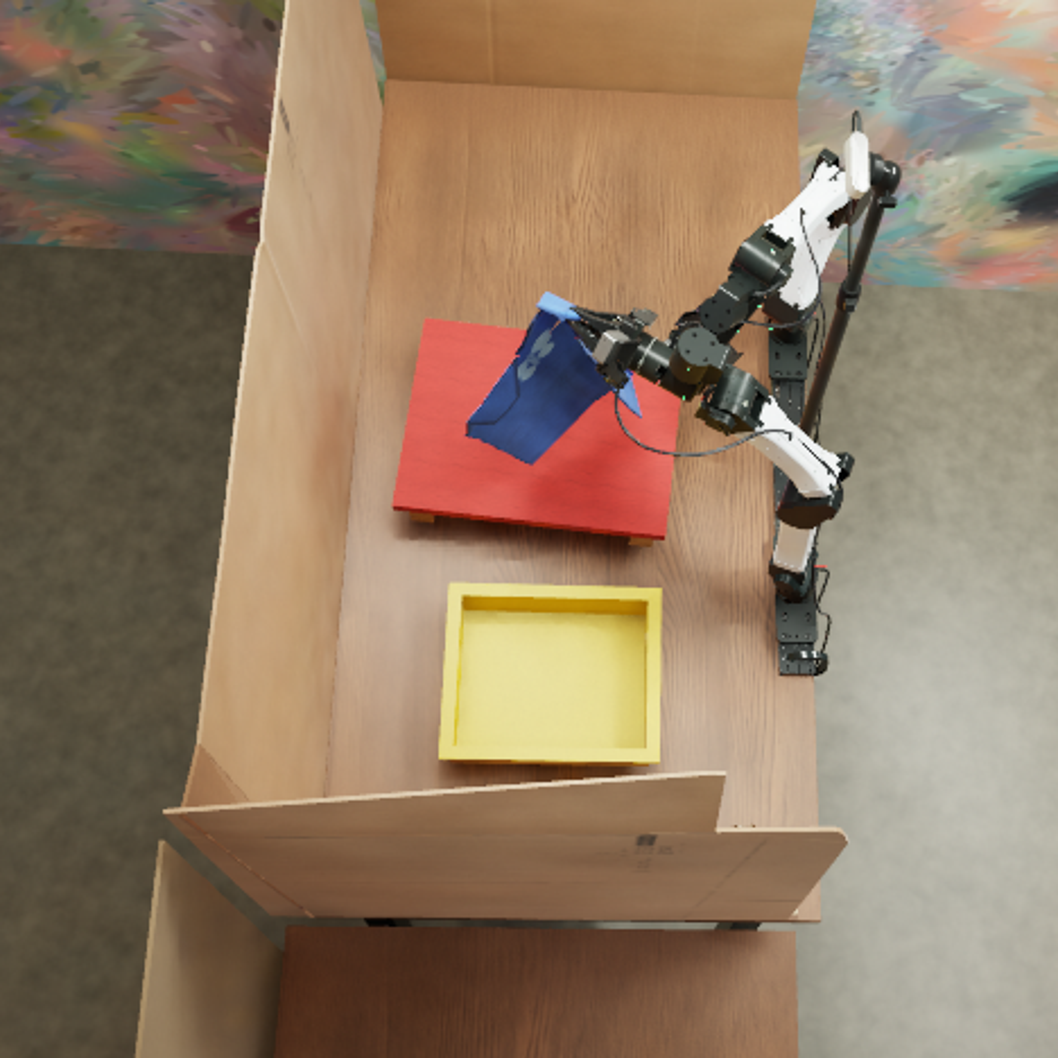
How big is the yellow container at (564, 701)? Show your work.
Actual size ≈ 35.1 cm
Edge pixels: (443, 672), (659, 676)
Apparent size = √((659 - 443)² + (676 - 672)²) = 216 px
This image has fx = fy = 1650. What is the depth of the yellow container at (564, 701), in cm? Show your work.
Depth = focal length · actual size / apparent size = 1650 · 35.1 / 216 = 268.1 cm
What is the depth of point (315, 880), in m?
2.279
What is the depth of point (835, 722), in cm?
354.5
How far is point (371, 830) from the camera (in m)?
1.986
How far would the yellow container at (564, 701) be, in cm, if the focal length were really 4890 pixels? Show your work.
Depth = focal length · actual size / apparent size = 4890 · 35.1 / 216 = 794.6 cm
